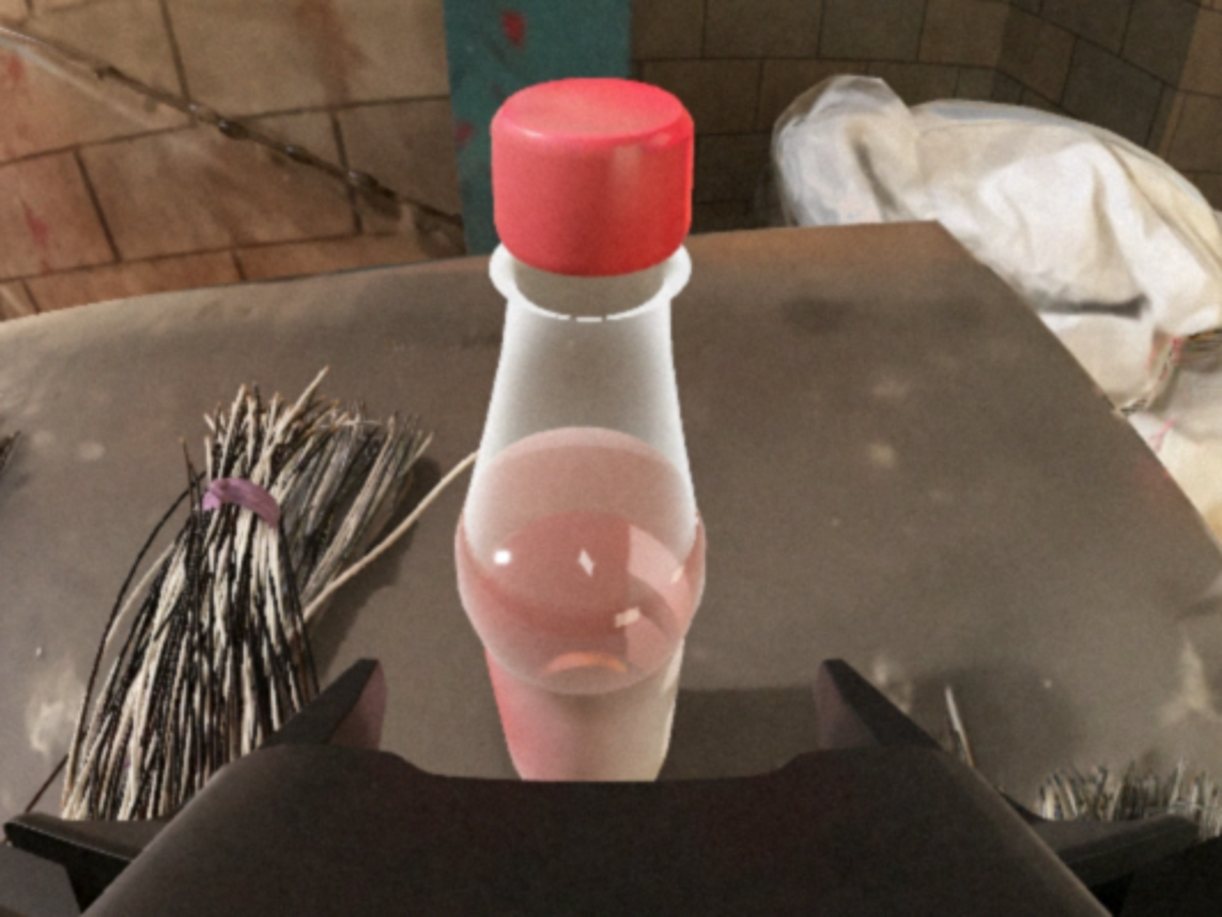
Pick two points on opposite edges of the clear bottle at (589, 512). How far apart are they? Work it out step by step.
Physical size ≈ 4.4 cm
Edge pixels: (462, 512), (697, 512)
Size in pixels = 697 − 462 = 235 px
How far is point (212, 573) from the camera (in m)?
0.23
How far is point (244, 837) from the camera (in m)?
0.03
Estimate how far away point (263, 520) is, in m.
0.27
